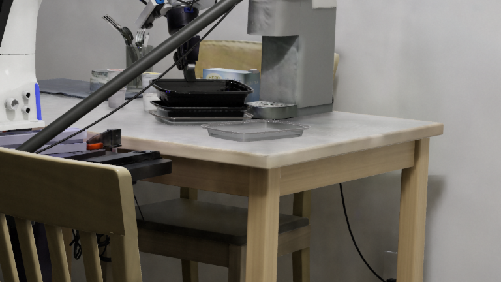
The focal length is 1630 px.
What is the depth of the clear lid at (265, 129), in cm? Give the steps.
Actual span ~ 23.1 cm
Endpoints: (208, 133), (310, 126)
Span in pixels = sqrt((310 - 208)**2 + (133 - 126)**2) = 102 px
Depth = focal length * actual span / span in pixels = 1630 * 23.1 / 102 = 369.1 cm
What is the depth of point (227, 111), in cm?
364.3
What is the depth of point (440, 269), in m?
4.052
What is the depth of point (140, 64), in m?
2.855
